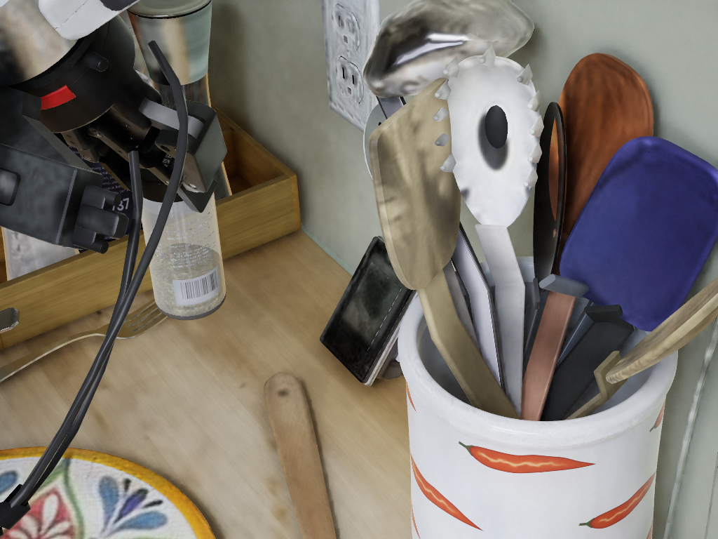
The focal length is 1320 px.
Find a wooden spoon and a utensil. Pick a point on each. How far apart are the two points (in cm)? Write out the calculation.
Wooden spoon: at (300, 436), depth ≈ 87.4 cm
Utensil: at (502, 140), depth ≈ 67.3 cm
Offset across the image ≈ 20.8 cm
Depth offset = 87.4 − 67.3 = 20.1 cm
Straight-line distance = √(offset across the image² + depth offset²) = √(20.8² + 20.1²) = 28.9 cm
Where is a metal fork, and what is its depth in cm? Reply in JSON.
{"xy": [14, 368], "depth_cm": 94.5}
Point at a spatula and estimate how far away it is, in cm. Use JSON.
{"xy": [431, 210], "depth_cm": 67.2}
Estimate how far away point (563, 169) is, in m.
0.669
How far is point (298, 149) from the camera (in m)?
1.047
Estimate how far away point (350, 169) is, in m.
0.978
